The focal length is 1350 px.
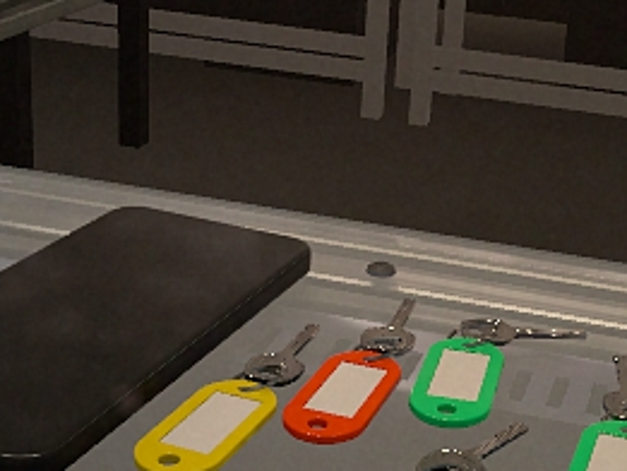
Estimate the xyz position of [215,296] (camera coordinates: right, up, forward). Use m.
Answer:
(-0.028, -0.018, 0.398)

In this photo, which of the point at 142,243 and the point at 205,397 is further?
the point at 142,243

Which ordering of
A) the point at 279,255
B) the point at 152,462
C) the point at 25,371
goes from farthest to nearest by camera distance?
the point at 279,255, the point at 25,371, the point at 152,462

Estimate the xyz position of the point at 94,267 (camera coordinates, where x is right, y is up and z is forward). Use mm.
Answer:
(-65, -10, 415)

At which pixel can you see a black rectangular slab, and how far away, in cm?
(118,282), 40.6 cm

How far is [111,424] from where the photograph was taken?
1.112ft

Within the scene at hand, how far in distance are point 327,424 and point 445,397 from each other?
3.5cm

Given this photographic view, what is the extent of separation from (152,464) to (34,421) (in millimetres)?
30

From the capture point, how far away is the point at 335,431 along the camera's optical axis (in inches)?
13.39

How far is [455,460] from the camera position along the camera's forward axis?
331 millimetres

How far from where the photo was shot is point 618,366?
1.248 ft

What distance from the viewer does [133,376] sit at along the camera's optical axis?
351 mm

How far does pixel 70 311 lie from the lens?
0.386 metres

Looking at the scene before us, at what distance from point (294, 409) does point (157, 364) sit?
0.038 meters

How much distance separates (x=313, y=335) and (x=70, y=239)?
0.091 m

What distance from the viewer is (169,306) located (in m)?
0.391

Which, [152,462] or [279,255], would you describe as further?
[279,255]

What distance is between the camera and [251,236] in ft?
1.454
